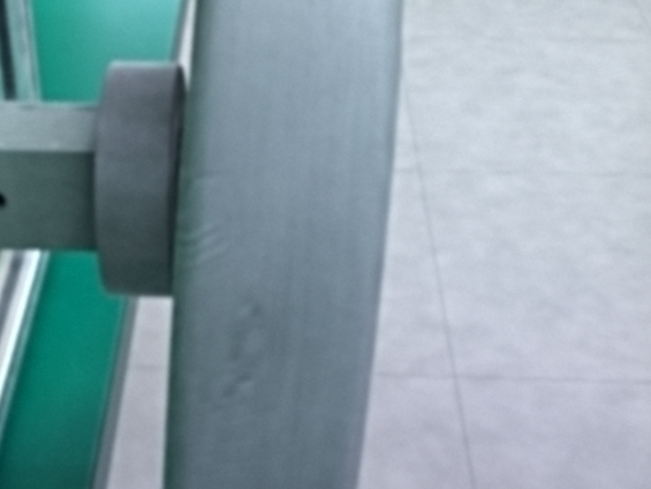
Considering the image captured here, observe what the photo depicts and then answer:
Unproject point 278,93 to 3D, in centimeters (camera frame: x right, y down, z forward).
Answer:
(-0.8, -2.5, 19.5)

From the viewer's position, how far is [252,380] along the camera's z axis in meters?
0.199

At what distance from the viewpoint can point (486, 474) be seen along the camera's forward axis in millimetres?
1629

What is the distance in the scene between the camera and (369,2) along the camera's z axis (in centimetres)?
19.9

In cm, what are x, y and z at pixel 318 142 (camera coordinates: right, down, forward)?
(-0.1, -1.7, 19.5)

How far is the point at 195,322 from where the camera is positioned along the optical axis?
197 mm

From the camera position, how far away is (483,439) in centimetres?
168.5

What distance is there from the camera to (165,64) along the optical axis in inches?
12.94

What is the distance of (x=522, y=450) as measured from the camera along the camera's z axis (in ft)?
5.486

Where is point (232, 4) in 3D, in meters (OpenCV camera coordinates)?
(-0.016, -0.040, 0.196)

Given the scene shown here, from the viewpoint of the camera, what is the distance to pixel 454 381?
178.5 centimetres

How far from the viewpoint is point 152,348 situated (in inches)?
71.16
